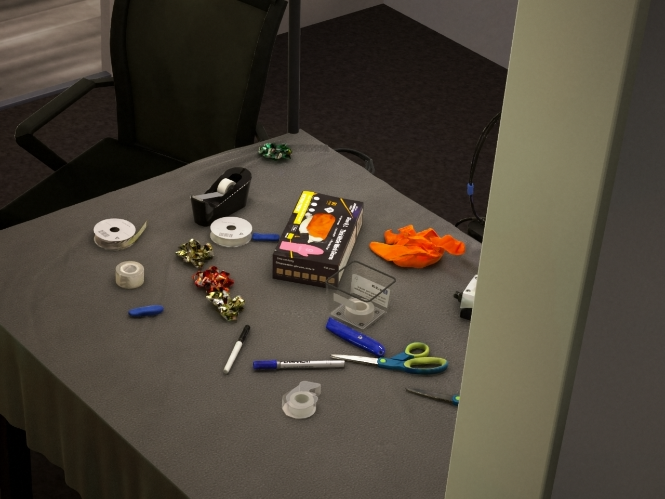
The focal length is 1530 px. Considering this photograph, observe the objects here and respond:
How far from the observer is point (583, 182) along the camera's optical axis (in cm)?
126.2

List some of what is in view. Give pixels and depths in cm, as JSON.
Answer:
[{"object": "black tape dispenser", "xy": [211, 208], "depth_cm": 305.4}, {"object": "blue capped marker", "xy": [280, 364], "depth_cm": 269.4}, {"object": "clear box", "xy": [341, 287], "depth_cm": 285.5}, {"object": "white ribbon spool", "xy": [110, 238], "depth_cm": 297.8}, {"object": "black glove box", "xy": [304, 239], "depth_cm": 295.0}, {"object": "gold bow", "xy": [196, 255], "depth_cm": 294.8}]

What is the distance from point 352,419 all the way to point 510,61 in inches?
54.91

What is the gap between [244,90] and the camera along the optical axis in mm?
3613

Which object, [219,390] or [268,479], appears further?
[219,390]

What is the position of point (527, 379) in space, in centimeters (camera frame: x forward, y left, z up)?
(139.8, -17.8, -11.9)

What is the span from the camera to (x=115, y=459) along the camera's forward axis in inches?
102.17

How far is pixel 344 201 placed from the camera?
308.0 cm

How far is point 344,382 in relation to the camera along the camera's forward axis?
268.3cm

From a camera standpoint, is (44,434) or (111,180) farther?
(111,180)

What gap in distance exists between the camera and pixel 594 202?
1.260 meters

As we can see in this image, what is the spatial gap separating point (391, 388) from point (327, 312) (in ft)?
0.803

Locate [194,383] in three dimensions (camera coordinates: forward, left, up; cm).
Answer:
(265.2, 24.0, -23.3)

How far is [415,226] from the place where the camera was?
3128 mm

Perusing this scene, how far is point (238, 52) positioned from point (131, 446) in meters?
1.350

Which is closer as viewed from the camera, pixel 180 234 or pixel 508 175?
pixel 508 175

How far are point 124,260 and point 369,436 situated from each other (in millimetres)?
672

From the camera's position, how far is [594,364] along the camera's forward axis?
133.8 centimetres
